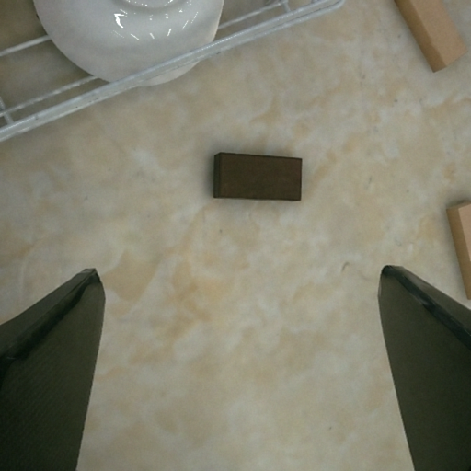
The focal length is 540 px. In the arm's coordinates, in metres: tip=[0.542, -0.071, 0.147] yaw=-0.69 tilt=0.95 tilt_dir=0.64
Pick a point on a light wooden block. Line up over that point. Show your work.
Light wooden block: at (423, 17)
Where the gripper would land: (135, 245)
Error right in the picture ≈ 0.214 m
Error up in the picture ≈ 0.166 m
Picture right, in the arm's axes = (cos(yaw), sin(yaw)) = (cos(-0.69), sin(-0.69)) = (0.771, -0.637)
Picture up, in the arm's axes = (-sin(yaw), cos(yaw)) = (0.637, 0.771)
Move = error right × picture right + error up × picture up = 0.214 × (0.771, -0.637) + 0.166 × (0.637, 0.771) = (0.271, -0.008) m
Goal = tip + move = (0.542, -0.071) + (0.271, -0.008) = (0.813, -0.079) m
Distance to move = √(0.271² + (-0.008)²) = 0.271 m
Already lined up (within 0.02 m)? 0.271 ≥ 0.02, so no
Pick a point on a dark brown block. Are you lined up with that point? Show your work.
Dark brown block: at (263, 186)
Where the gripper would land: (135, 245)
Error right in the picture ≈ 0.085 m
Error up in the picture ≈ 0.039 m
Picture right, in the arm's axes = (cos(yaw), sin(yaw)) = (cos(-0.69), sin(-0.69)) = (0.771, -0.637)
Picture up, in the arm's axes = (-sin(yaw), cos(yaw)) = (0.637, 0.771)
Move = error right × picture right + error up × picture up = 0.085 × (0.771, -0.637) + 0.039 × (0.637, 0.771) = (0.090, -0.024) m
Goal = tip + move = (0.542, -0.071) + (0.090, -0.024) = (0.632, -0.095) m
Distance to move = √(0.090² + (-0.024)²) = 0.093 m
Lined up (within 0.02 m)? 0.093 ≥ 0.02, so no
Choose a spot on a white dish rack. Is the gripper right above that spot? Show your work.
White dish rack: at (283, 19)
Where the gripper would land: (135, 245)
Error right in the picture ≈ 0.058 m
Error up in the picture ≈ 0.112 m
Picture right, in the arm's axes = (cos(yaw), sin(yaw)) = (cos(-0.69), sin(-0.69)) = (0.771, -0.637)
Picture up, in the arm's axes = (-sin(yaw), cos(yaw)) = (0.637, 0.771)
Move = error right × picture right + error up × picture up = 0.058 × (0.771, -0.637) + 0.112 × (0.637, 0.771) = (0.116, 0.049) m
Goal = tip + move = (0.542, -0.071) + (0.116, 0.049) = (0.658, -0.022) m
Distance to move = √(0.116² + 0.049²) = 0.126 m
Lined up (within 0.02 m)? 0.126 ≥ 0.02, so no
